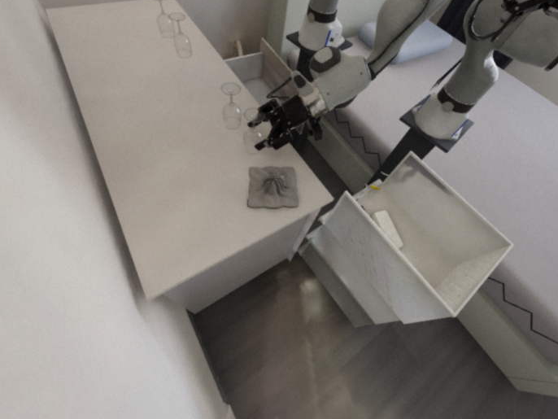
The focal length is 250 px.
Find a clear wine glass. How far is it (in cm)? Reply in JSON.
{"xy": [255, 117], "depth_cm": 65.0}
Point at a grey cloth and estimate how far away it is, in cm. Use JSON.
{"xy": [271, 184], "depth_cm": 64.8}
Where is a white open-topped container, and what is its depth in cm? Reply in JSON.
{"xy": [424, 286], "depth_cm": 64.1}
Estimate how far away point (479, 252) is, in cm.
81.9
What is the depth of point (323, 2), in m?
0.925
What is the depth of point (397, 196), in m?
1.001
